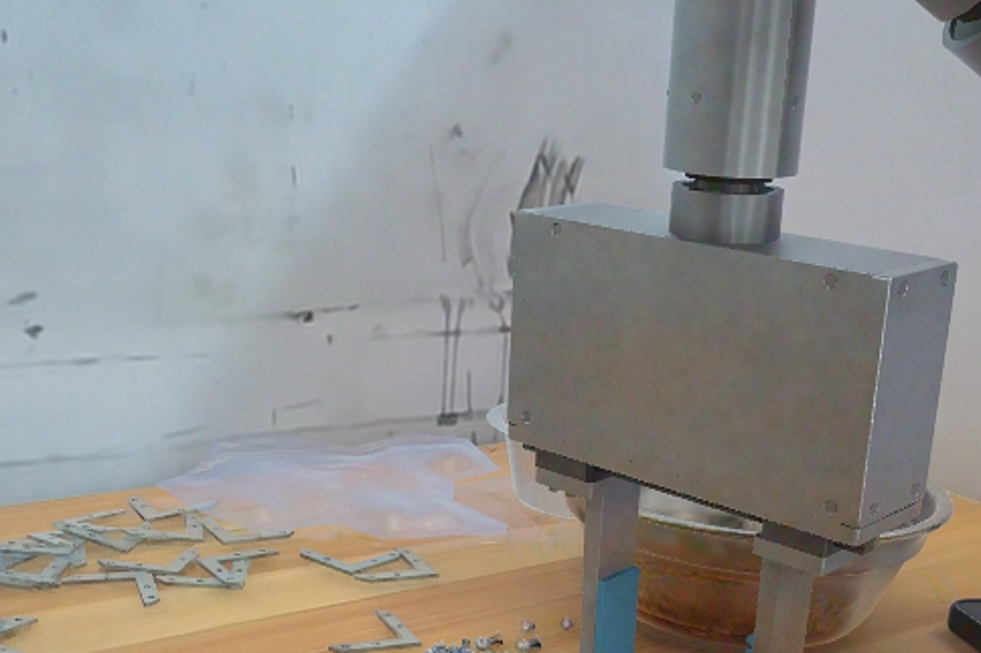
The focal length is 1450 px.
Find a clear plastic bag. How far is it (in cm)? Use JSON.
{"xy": [428, 467], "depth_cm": 89.8}
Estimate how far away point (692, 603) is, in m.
0.665
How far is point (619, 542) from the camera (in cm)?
53.2
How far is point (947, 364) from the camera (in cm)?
97.4
